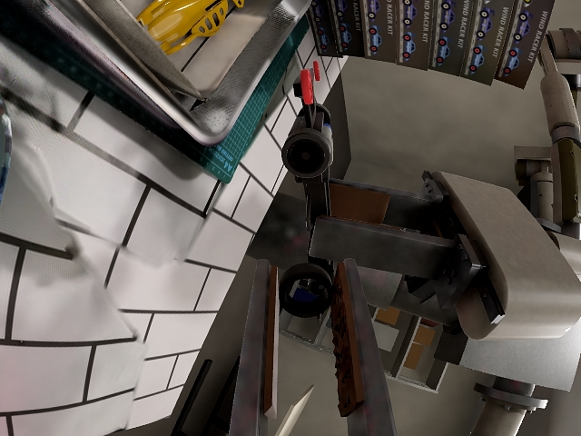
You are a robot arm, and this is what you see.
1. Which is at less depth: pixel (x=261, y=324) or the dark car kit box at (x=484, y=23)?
Pixel (x=261, y=324).
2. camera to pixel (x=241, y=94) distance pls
20.2 cm.
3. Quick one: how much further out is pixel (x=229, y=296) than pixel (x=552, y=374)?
158.8 cm.
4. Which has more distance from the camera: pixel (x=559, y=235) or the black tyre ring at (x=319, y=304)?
Pixel (x=559, y=235).
